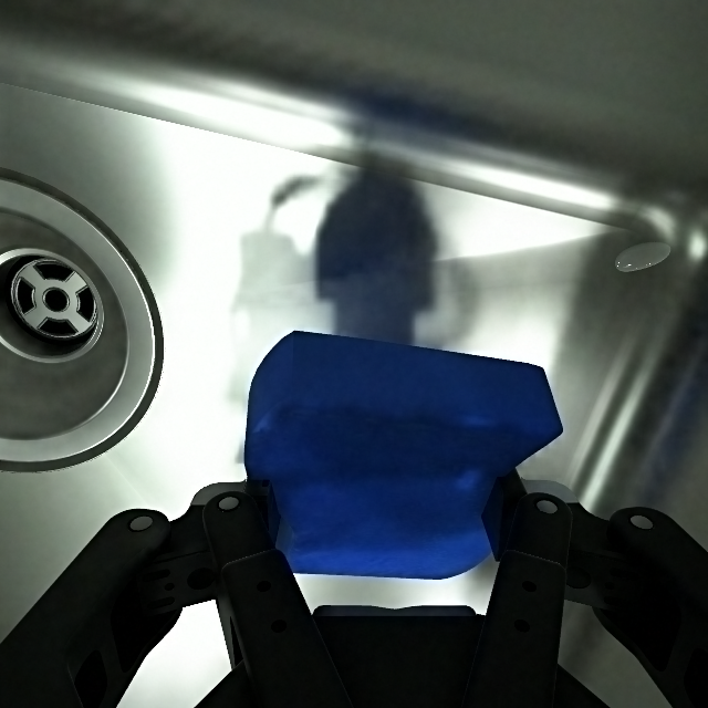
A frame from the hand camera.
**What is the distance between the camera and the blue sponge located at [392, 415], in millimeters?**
114

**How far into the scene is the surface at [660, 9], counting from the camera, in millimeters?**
82

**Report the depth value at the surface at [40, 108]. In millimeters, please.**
170

